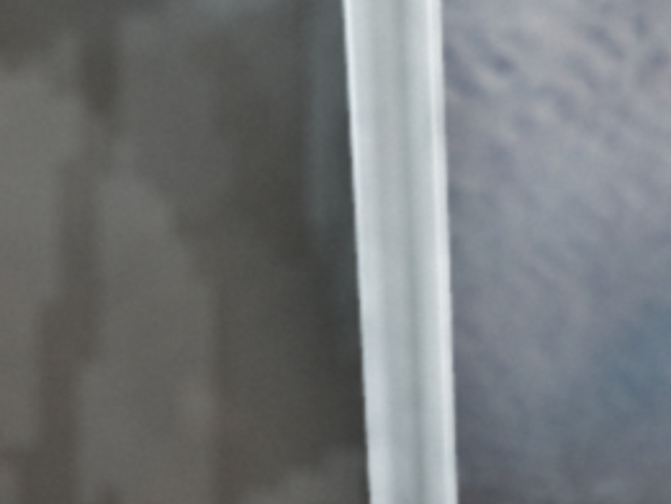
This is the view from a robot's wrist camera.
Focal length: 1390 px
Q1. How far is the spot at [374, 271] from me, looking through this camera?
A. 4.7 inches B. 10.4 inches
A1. A

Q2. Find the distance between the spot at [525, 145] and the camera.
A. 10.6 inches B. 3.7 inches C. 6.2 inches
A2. C

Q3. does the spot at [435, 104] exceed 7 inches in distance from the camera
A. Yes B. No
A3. B

